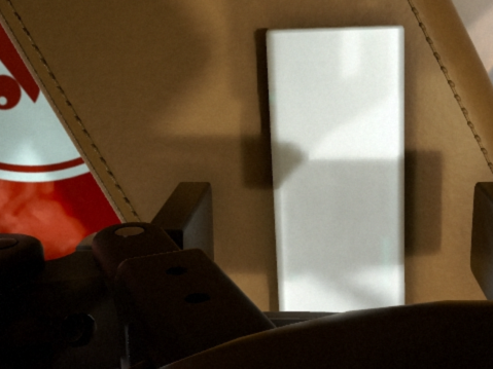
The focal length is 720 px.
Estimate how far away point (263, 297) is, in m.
0.192
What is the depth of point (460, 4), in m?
0.846
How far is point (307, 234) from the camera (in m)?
0.179
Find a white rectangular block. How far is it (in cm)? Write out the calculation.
Location: (342, 77)
Edges: (272, 171), (404, 166)
Size in pixels = √((404 − 272)² + (171 − 166)²) = 132 px
Physical size ≈ 3.2 cm
Depth = focal length × physical size / size in pixels = 720 × 3.2 / 132 = 17.5 cm
